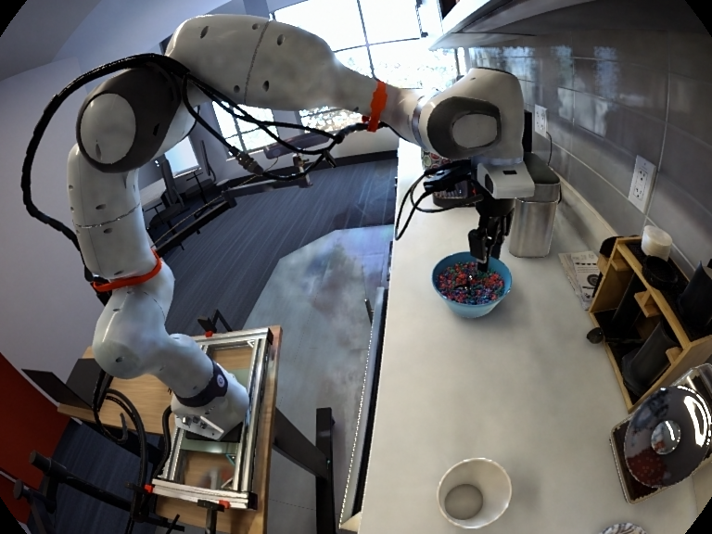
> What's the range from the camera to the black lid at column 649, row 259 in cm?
31.3
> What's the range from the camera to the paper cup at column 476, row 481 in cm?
30.6
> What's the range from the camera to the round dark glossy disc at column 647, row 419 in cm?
19.5
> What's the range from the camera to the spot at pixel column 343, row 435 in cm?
123.2
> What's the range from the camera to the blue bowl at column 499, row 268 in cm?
60.4
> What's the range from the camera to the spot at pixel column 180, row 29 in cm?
19.0
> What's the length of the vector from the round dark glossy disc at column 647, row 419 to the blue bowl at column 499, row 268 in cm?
45.1
